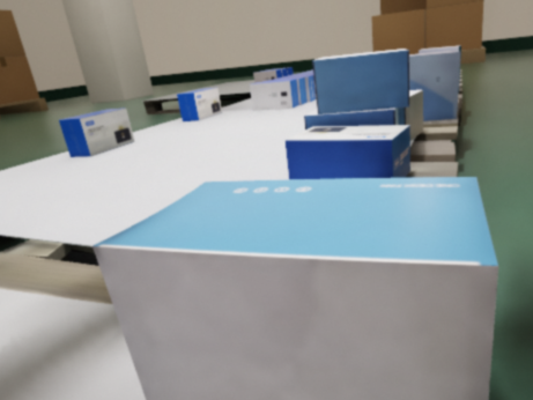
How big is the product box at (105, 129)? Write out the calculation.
Physical size: about 17.4 cm
Edge pixels: (64, 140), (130, 124)
Size in pixels = sqrt((130 - 64)^2 + (140 - 124)^2) = 68 px
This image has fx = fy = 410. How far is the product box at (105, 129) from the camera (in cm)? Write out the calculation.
Depth = focal length * physical size / size in pixels = 410 * 17.4 / 68 = 104.9 cm
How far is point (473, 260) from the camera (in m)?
0.128
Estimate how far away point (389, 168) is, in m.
0.546
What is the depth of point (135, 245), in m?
0.166
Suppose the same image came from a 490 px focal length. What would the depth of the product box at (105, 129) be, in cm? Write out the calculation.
Depth = focal length * physical size / size in pixels = 490 * 17.4 / 68 = 125.4 cm
